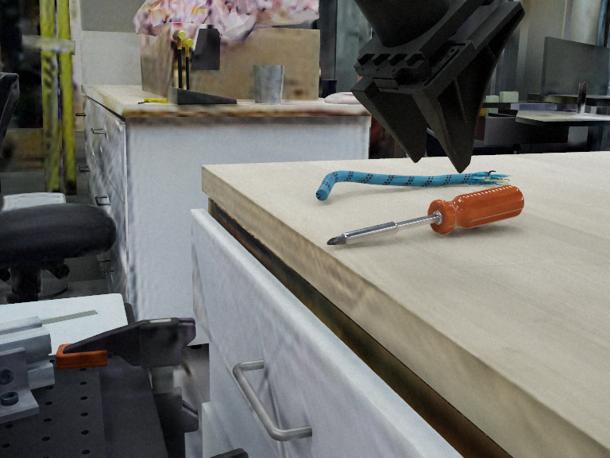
the blue rope located at (355, 176) camera distance (millimeters) ... 693
the orange screwdriver located at (463, 215) depth estimate (millimeters) ... 529
estimated depth of the drawer located at (280, 334) (millimeters) ... 522
point (328, 147) depth estimate (millimeters) ... 2173
point (198, 260) distance from lens (millimeters) ... 822
point (336, 147) depth (millimeters) ... 2183
range offset point (198, 101) behind point (193, 429) (millimeters) ... 1345
point (567, 274) vs point (351, 183) closest ... point (567, 274)
